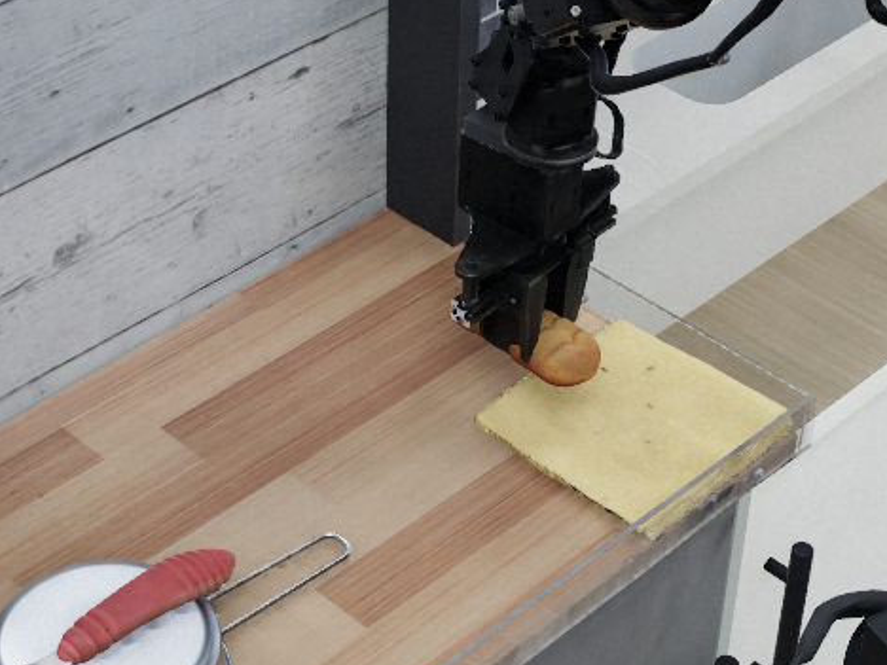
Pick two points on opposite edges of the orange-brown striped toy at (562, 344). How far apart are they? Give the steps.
True size ≈ 2.8 cm
Edges: (540, 378), (576, 325)
Size in pixels = √((576 - 540)² + (378 - 325)²) = 64 px
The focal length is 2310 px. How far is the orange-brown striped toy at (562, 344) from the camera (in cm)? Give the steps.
Depth = focal length × true size / size in pixels = 2310 × 2.8 / 64 = 101.1 cm
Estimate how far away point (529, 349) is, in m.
0.991
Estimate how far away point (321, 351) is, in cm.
107.0
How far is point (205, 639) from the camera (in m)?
0.886
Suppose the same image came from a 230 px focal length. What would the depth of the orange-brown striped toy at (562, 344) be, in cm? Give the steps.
Depth = focal length × true size / size in pixels = 230 × 2.8 / 64 = 10.1 cm
